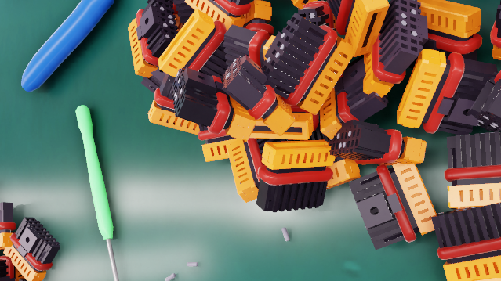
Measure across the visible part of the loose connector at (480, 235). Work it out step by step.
Physical span ≈ 2.9 cm
Endpoints: (475, 207), (489, 278)
Span in the image = √((489 − 475)² + (278 − 207)²) = 72 px
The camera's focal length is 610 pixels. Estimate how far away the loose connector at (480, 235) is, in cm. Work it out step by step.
Distance from the camera = focal length × physical span / span in the image = 610 × 2.9 / 72 = 24.6 cm
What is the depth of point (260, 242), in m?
0.319
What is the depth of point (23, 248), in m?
0.397
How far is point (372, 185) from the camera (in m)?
0.269
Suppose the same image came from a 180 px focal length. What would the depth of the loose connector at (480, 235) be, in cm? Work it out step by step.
Distance from the camera = focal length × physical span / span in the image = 180 × 2.9 / 72 = 7.2 cm
